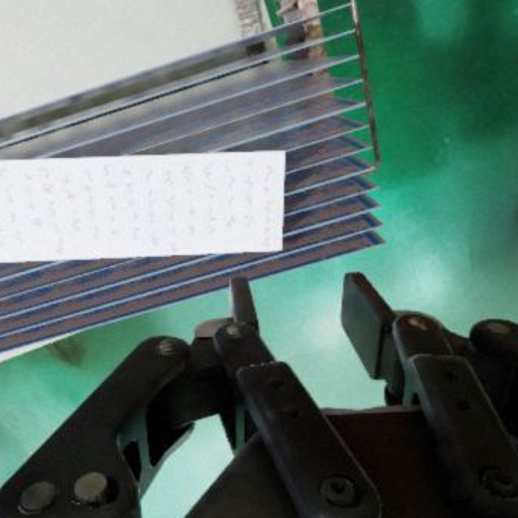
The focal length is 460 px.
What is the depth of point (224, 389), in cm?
12.1
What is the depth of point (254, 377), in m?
0.096
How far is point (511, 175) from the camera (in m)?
1.542
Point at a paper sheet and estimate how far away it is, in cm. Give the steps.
Location: (6, 205)
Opposite edges: (114, 156), (118, 258)
Size in the image = √((118 − 114)² + (258 − 156)²) = 102 px
Physical size ≈ 6.9 cm
Distance = focal length × physical size ÷ size in the image = 460 × 6.9 ÷ 102 = 31.1 cm
